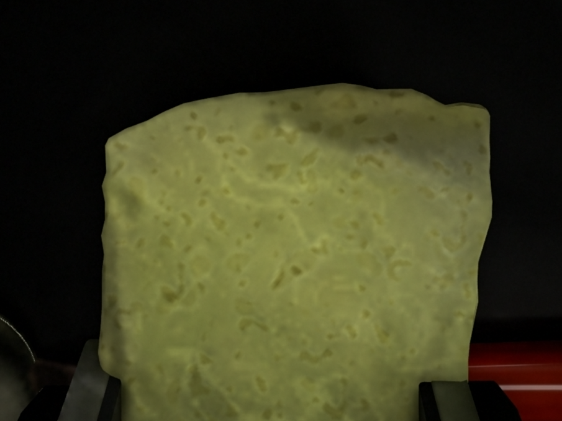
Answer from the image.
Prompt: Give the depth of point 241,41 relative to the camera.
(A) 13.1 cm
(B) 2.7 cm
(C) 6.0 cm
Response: (A) 13.1 cm

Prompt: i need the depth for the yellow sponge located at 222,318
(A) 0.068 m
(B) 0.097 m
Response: (B) 0.097 m

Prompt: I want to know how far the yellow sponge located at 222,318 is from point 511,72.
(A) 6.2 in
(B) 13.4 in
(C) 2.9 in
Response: (C) 2.9 in

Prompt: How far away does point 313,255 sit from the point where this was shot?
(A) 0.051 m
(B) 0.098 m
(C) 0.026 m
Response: (B) 0.098 m

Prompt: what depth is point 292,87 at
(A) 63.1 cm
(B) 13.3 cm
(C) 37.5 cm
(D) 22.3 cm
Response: (B) 13.3 cm

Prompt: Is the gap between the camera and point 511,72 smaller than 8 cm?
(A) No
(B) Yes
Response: (A) No

